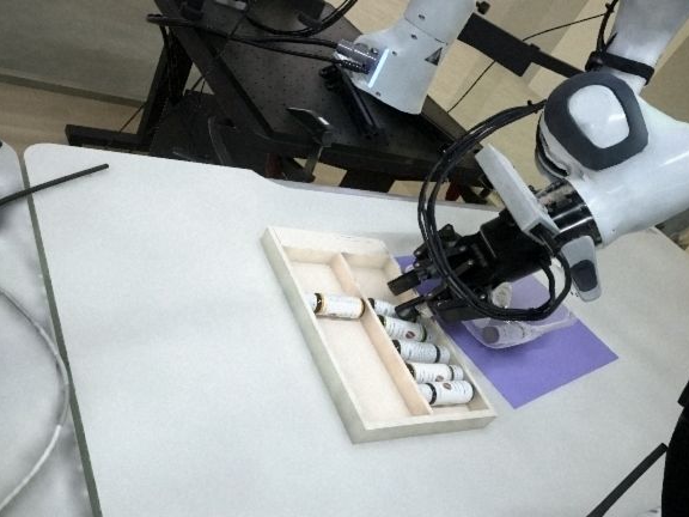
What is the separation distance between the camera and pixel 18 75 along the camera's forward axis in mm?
1988

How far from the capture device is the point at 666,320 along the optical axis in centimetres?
114.4

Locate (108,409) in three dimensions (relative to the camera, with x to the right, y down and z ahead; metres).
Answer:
(-0.183, 0.117, 0.432)

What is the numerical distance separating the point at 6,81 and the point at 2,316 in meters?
1.917

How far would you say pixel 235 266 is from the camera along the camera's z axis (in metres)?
0.639

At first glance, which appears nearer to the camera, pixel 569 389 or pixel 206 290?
pixel 206 290

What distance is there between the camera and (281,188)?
82.5 cm

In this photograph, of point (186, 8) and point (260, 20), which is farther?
point (260, 20)

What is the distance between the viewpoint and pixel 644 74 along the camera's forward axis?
71.1 centimetres

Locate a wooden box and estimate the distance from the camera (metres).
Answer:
(349, 364), 0.605 metres

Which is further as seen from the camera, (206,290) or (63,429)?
(206,290)

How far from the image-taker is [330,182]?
260.3 centimetres

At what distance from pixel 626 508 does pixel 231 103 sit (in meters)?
0.764

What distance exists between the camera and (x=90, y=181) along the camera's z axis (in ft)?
2.066

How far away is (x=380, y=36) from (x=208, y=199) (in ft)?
1.892

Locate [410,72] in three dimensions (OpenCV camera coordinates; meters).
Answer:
(0.122, -0.347, 1.079)

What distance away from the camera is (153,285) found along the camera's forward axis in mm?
555

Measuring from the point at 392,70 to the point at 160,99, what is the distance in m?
1.112
